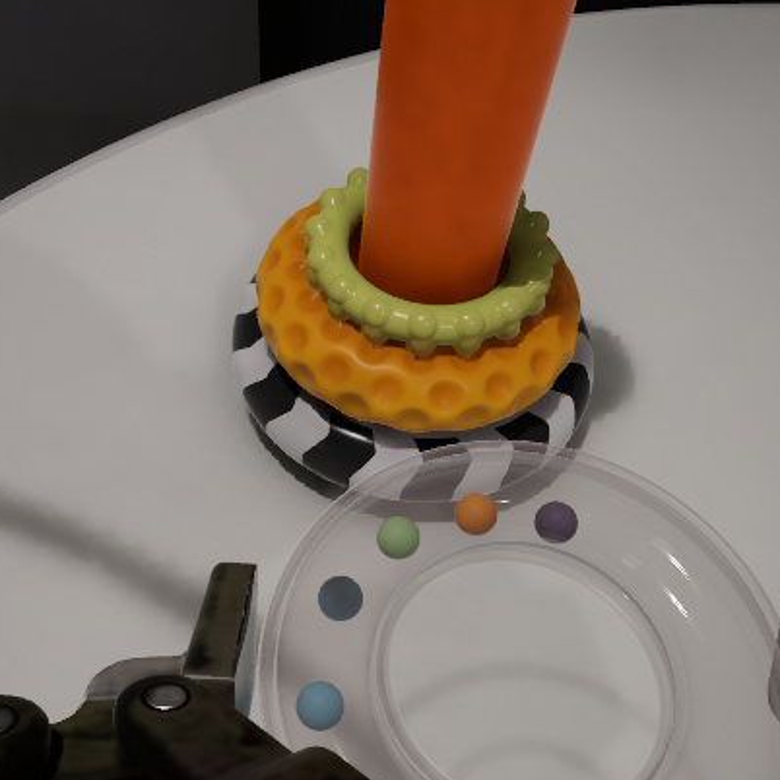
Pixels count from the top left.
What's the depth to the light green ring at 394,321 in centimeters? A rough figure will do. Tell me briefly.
24 cm or so.
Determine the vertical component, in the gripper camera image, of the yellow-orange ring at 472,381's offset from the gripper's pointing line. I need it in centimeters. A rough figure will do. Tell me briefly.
Offset is 2 cm up.
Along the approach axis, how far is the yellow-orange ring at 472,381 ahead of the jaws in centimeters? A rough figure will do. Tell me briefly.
8 cm ahead.
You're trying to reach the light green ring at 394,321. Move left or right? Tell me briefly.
Looks like left.
